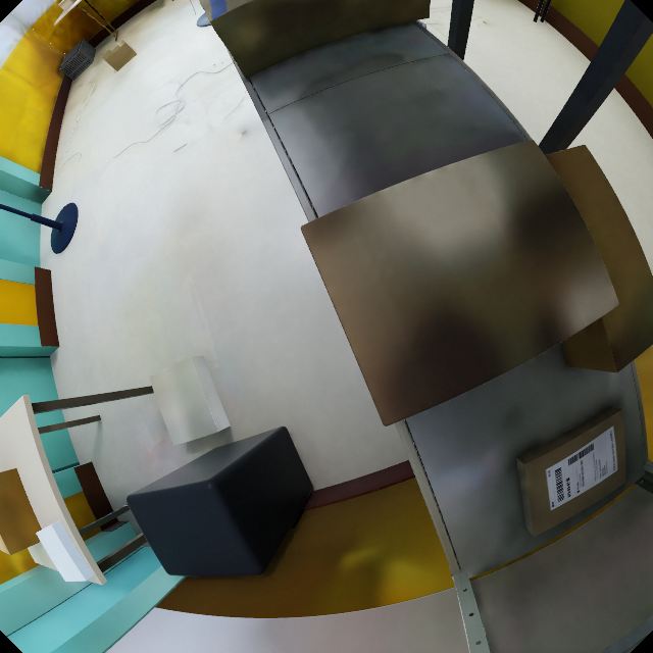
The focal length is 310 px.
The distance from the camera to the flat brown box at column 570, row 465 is 29.7 centimetres.
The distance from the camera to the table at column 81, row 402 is 79.9 centimetres.
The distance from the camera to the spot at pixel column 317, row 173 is 42.0 centimetres.
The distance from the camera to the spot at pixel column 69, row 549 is 48.3 centimetres.
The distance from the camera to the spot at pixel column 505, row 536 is 33.5 centimetres.
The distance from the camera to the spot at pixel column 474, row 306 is 22.0 centimetres.
